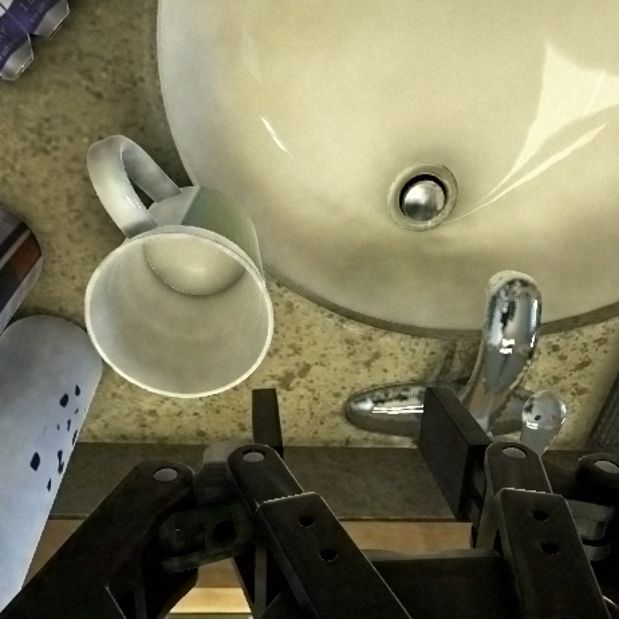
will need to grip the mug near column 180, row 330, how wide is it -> I'd say 7.7 centimetres.
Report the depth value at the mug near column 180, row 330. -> Roughly 35.6 centimetres from the viewpoint.
